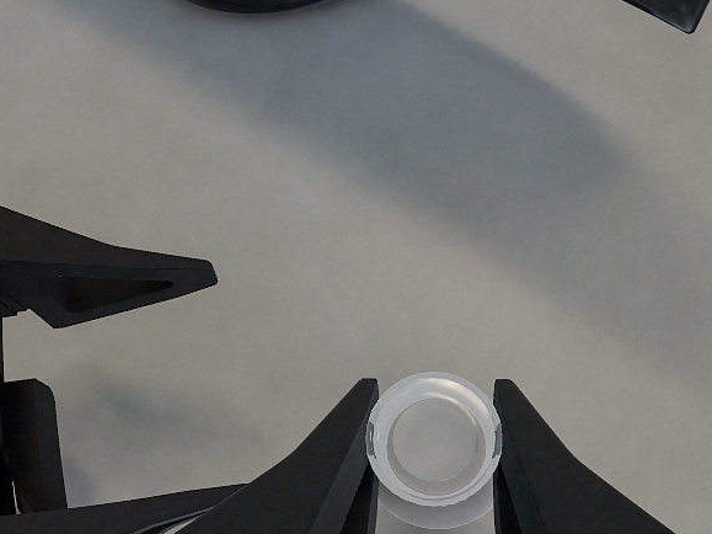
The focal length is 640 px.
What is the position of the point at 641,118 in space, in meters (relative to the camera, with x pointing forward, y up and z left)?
(0.316, 0.079, -0.153)

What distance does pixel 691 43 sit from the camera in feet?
1.08

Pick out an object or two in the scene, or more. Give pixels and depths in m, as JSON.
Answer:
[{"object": "clear bottle cap", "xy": [455, 430], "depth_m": 0.096}]

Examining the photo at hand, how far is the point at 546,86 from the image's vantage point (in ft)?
1.08

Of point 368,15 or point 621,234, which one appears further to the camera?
point 368,15

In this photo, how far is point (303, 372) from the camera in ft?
0.96

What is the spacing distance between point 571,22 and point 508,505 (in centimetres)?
31.9

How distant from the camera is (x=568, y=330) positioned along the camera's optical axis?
28.3 centimetres

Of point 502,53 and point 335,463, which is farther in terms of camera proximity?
point 502,53

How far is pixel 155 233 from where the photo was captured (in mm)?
324

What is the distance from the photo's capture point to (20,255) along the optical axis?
181 millimetres

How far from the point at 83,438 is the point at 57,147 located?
16.9cm

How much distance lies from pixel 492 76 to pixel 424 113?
1.75 inches

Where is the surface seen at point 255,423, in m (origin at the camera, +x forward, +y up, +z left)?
(0.286, -0.071, 0.046)

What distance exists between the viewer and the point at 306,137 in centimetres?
33.3

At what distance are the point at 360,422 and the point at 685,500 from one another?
22.8 centimetres

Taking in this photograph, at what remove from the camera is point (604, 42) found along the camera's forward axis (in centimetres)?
33.5

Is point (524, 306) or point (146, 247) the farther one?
point (146, 247)
